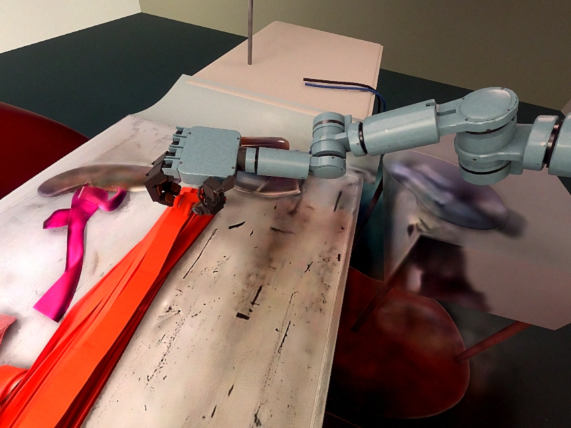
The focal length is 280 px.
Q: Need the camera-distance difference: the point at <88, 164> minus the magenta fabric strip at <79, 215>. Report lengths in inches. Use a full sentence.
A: The depth of the point at <88, 164> exceeds that of the magenta fabric strip at <79, 215> by 4.8 inches.
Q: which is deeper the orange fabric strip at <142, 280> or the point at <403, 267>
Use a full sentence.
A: Comparing how far the orange fabric strip at <142, 280> and the point at <403, 267> are from the camera, the farther is the point at <403, 267>.
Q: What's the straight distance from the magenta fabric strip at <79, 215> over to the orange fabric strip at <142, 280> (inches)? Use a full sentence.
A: The actual distance between the magenta fabric strip at <79, 215> and the orange fabric strip at <142, 280> is close to 8.9 inches.
